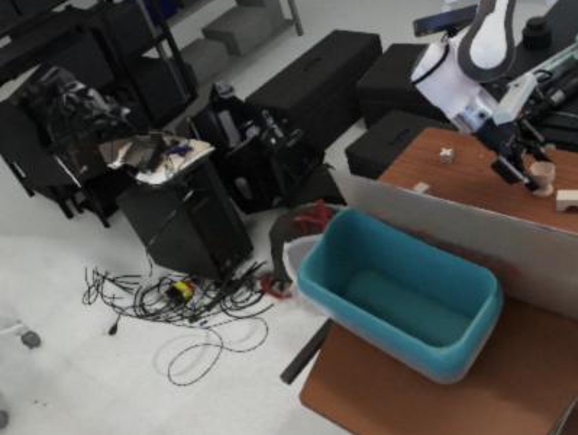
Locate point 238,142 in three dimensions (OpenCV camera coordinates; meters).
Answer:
(-0.187, -0.275, 2.300)

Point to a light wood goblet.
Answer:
(548, 174)

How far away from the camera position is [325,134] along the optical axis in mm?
2946

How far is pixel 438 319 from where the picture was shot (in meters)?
1.278

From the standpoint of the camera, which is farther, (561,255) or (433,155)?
(433,155)

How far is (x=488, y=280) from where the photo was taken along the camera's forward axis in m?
1.124

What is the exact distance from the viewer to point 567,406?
3.493 ft

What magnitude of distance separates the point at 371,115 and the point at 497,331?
72.47 inches

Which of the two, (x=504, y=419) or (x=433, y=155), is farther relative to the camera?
(x=433, y=155)

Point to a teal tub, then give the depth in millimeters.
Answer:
(442,321), 1272 millimeters

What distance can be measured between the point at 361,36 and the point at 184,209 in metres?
1.398

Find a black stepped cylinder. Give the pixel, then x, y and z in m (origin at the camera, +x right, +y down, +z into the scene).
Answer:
(536, 39), at (0.703, -0.504, 1.757)

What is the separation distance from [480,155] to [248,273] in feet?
4.027

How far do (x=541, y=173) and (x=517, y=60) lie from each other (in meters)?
0.636

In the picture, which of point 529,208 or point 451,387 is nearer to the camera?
point 451,387

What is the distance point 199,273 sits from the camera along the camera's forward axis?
98.41 inches

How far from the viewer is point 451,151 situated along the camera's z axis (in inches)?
56.24

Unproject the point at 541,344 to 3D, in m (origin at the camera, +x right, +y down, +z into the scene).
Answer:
(0.478, 0.240, 1.170)

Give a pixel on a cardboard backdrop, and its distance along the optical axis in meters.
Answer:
(496, 242), 1.115 meters

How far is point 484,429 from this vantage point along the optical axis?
3.531 ft

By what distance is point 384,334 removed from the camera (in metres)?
1.102
